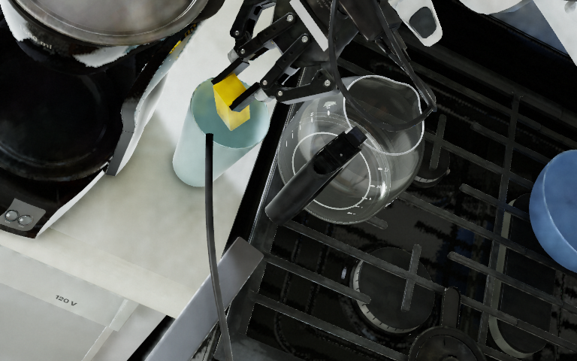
the black stovetop at (533, 331) z-depth:
110 cm
depth of the yellow block at (225, 89):
89 cm
proximity winner the spot at (559, 323) vs the spot at (116, 85):
The spot at (116, 85)
farther of the spot at (213, 302) and the spot at (327, 257):
The spot at (327, 257)
sensor-to-spot at (36, 292) distance:
110 cm
lens-to-spot at (455, 269) distance:
117 cm
